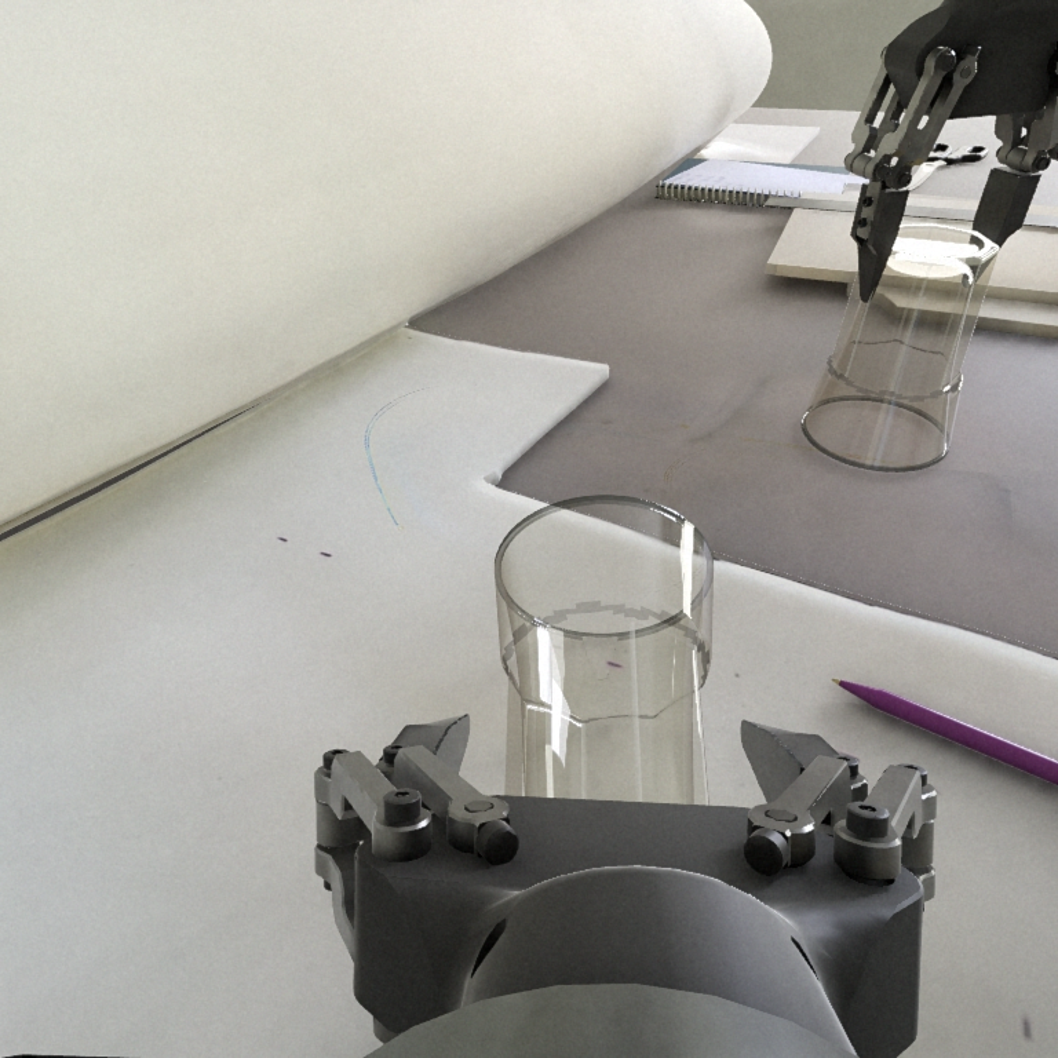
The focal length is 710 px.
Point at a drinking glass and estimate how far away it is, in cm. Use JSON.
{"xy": [621, 708], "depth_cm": 21.0}
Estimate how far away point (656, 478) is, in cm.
42.9
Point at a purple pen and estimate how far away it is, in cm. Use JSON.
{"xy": [916, 710], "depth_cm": 27.3}
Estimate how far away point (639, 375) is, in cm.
53.1
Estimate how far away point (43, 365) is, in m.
0.292
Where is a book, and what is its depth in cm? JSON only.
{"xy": [752, 199], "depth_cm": 83.5}
